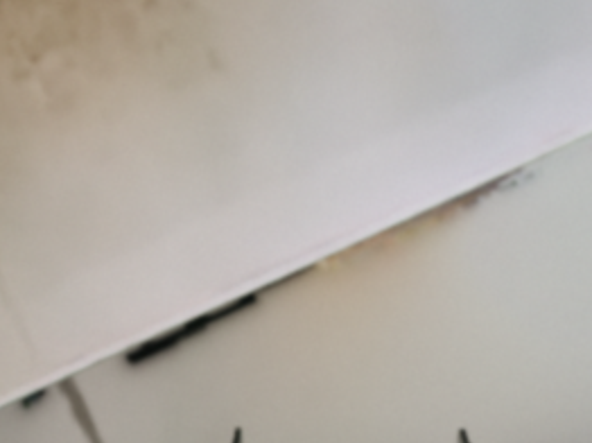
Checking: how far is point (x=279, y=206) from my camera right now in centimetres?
roughly 17.8 cm

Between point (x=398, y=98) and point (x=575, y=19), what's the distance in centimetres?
roughly 3.7 cm

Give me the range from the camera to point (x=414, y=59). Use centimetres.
roughly 17.9 cm

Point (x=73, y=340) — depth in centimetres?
roughly 17.8 cm

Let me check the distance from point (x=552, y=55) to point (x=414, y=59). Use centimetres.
roughly 2.6 cm

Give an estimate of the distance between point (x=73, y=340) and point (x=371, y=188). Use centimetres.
roughly 6.2 cm

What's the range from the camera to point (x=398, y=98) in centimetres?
roughly 17.8 cm

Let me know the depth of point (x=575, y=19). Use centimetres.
roughly 17.8 cm

